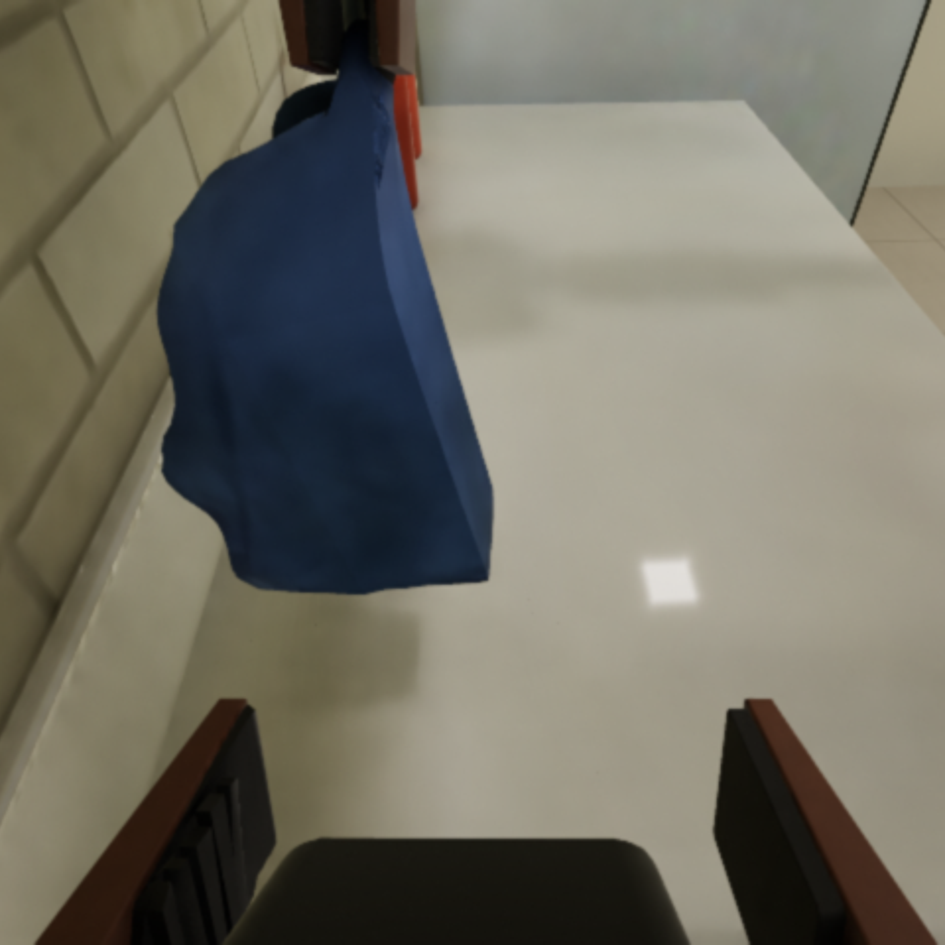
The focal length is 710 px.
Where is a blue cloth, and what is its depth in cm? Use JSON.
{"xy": [345, 501], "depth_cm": 26.3}
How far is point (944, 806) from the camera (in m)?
0.350
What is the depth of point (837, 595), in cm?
43.9
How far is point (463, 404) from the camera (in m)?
0.298
